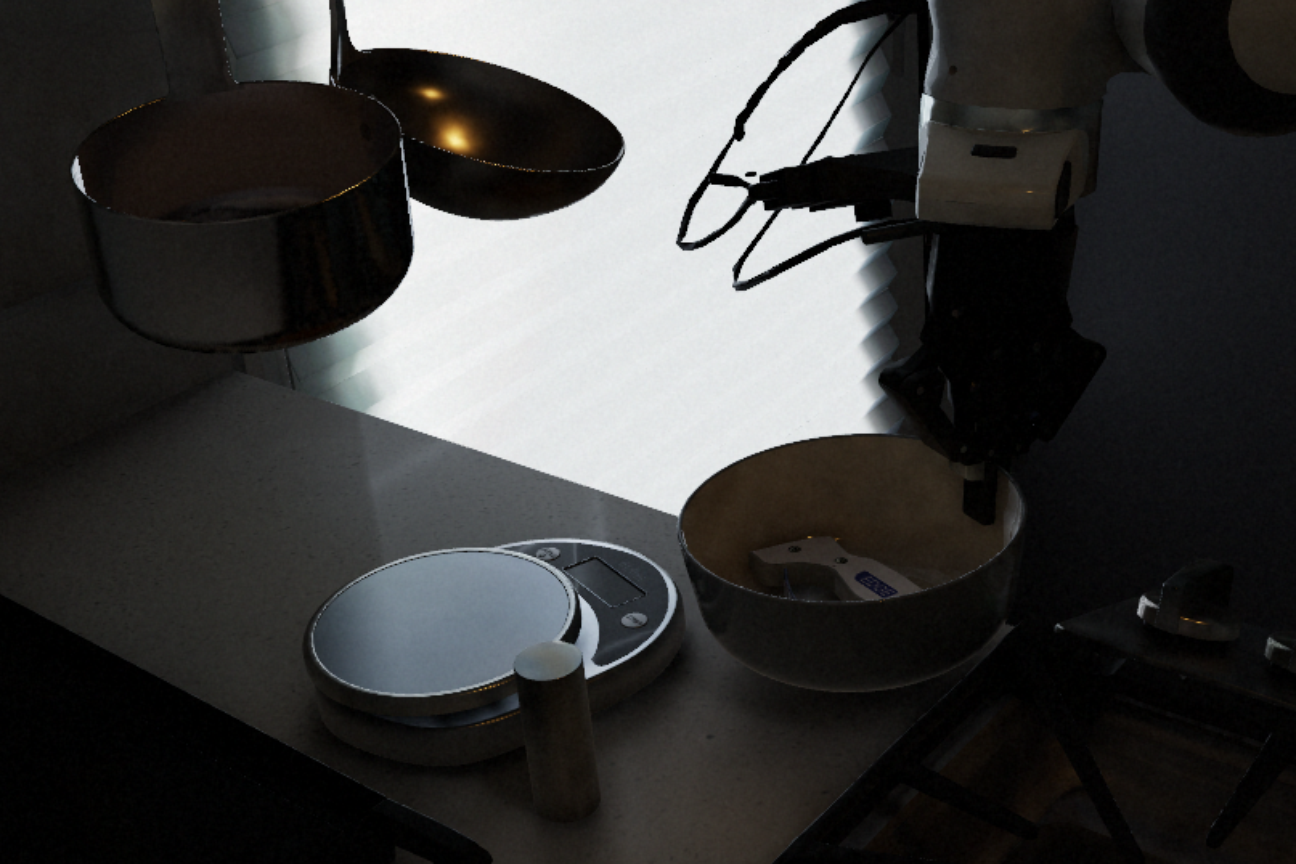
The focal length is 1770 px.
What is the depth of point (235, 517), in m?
1.122
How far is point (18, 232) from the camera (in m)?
1.192
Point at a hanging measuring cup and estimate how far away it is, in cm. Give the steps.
Location: (260, 195)
Endpoints: (91, 132), (374, 95)
Span in the image = √((374 − 91)² + (132 − 95)²) = 285 px
True span ≈ 6.5 cm
Distance from the camera = focal length × true span ÷ span in the image = 1770 × 6.5 ÷ 285 = 40.4 cm
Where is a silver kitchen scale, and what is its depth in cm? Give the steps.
Location: (460, 643)
Endpoints: (315, 684), (684, 610)
Span in the image = √((684 − 315)² + (684 − 610)²) = 376 px
True span ≈ 19.6 cm
Distance from the camera = focal length × true span ÷ span in the image = 1770 × 19.6 ÷ 376 = 92.3 cm
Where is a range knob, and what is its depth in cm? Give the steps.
Location: (1181, 604)
Endpoints: (1189, 559), (1189, 642)
Span in the image = 642 − 559 = 83 px
True span ≈ 4.3 cm
Distance from the camera = focal length × true span ÷ span in the image = 1770 × 4.3 ÷ 83 = 91.7 cm
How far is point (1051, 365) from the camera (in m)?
0.943
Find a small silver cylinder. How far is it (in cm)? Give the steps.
Location: (566, 779)
Endpoints: (547, 641), (574, 822)
Span in the image = √((574 − 547)² + (822 − 641)²) = 183 px
True span ≈ 8.7 cm
Distance from the camera = focal length × true span ÷ span in the image = 1770 × 8.7 ÷ 183 = 84.1 cm
